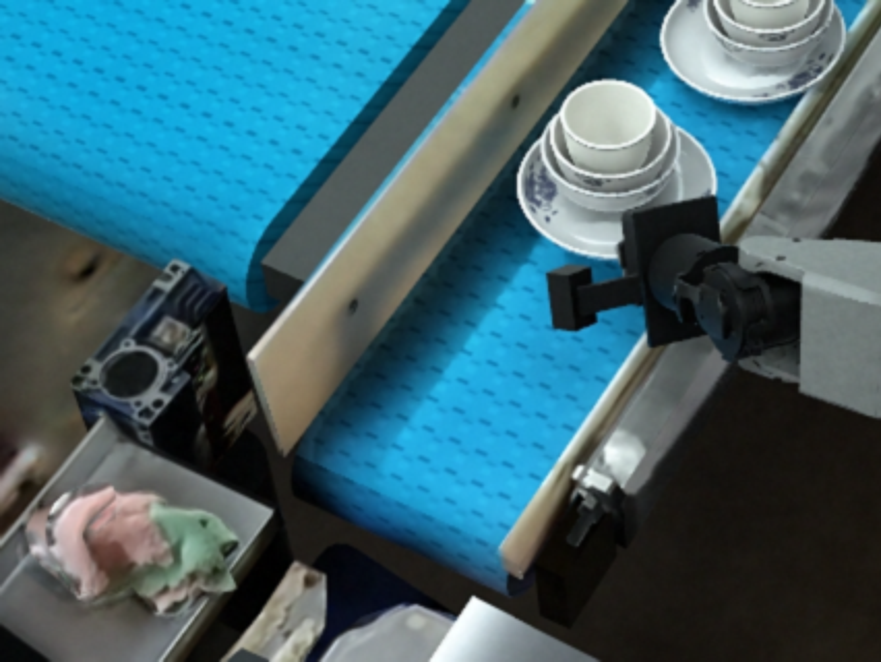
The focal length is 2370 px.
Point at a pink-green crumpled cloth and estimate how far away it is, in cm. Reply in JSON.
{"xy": [201, 547], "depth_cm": 173.8}
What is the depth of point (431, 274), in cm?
189.8
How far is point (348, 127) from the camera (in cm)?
205.3
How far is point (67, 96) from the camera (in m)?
2.09
